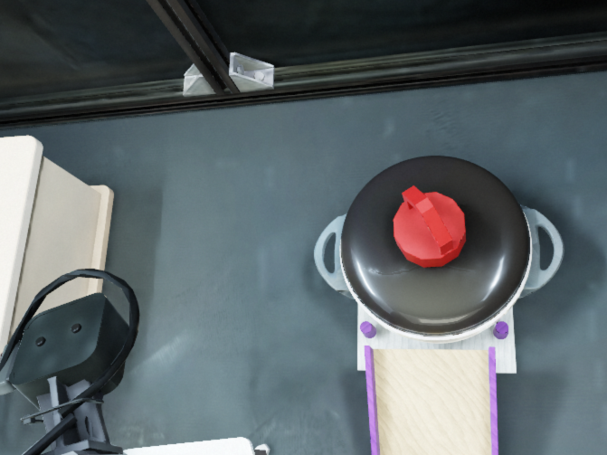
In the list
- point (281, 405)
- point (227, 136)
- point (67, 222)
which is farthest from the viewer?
point (227, 136)

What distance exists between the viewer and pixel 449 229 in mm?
372

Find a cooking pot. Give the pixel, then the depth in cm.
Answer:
[339, 279], 42.4 cm

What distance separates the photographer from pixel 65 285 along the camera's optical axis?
48.5 cm

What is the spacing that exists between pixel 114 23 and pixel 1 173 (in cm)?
13.5

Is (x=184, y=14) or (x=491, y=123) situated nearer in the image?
(x=184, y=14)

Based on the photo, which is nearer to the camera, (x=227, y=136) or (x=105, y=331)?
(x=105, y=331)

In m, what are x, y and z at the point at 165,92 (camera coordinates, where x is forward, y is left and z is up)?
(0.549, 0.117, 0.114)

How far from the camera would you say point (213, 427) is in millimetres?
466

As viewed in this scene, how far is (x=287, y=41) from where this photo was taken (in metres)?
0.493

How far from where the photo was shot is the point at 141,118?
56.2 centimetres

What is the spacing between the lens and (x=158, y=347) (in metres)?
0.494

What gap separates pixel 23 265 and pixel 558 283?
36.0 centimetres

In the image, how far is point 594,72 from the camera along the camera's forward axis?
0.480m

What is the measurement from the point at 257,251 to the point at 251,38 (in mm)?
161

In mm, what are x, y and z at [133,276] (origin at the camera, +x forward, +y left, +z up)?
(518, 135, -39)

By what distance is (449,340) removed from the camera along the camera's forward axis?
1.284ft

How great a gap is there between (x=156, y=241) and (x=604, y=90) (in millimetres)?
355
